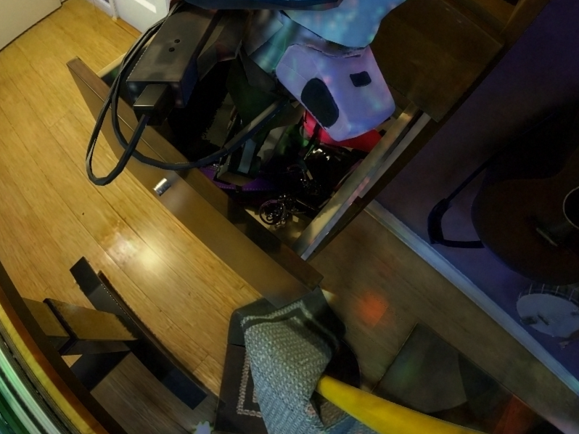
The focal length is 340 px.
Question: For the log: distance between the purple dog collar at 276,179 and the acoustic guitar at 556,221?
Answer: About 589 mm.

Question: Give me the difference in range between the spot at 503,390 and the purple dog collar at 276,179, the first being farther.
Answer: About 749 mm.

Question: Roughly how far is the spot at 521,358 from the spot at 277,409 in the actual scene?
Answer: About 1172 mm.

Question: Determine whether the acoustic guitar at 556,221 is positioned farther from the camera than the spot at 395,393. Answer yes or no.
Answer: No.

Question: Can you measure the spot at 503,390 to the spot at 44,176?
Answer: About 2212 mm.

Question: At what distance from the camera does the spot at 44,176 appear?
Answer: About 1201 mm.

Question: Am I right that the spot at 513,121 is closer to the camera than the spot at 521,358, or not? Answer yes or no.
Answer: Yes.

